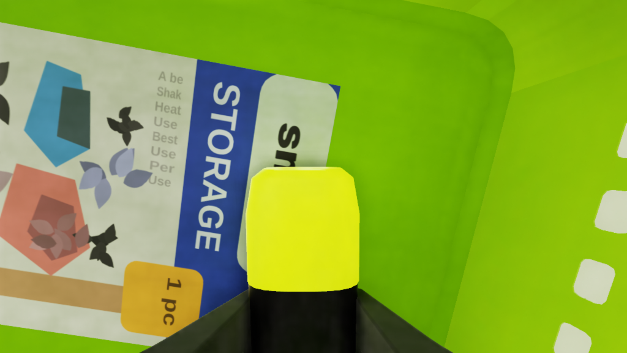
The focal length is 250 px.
Query: I want to know how far point [112, 328] is from the camera. Give it in inches. No need to be exact.
Result: Around 3 inches
Query: Depth to point [408, 102], please. Give it in inches. No need to be exact.
Result: Around 3 inches
Query: please estimate depth for point [366, 116]
Give it in inches. No need to be exact.
Result: Around 3 inches
Query: What's the camera's distance to point [375, 201] in inches? No need to be exact.
Result: Around 3 inches
Query: How far are point [375, 201] and point [314, 147] from each other in inches? No need to be exact.
Result: Around 1 inch
Query: What's the camera depth reading for point [75, 127] in inches? No need to be exact.
Result: Around 3 inches
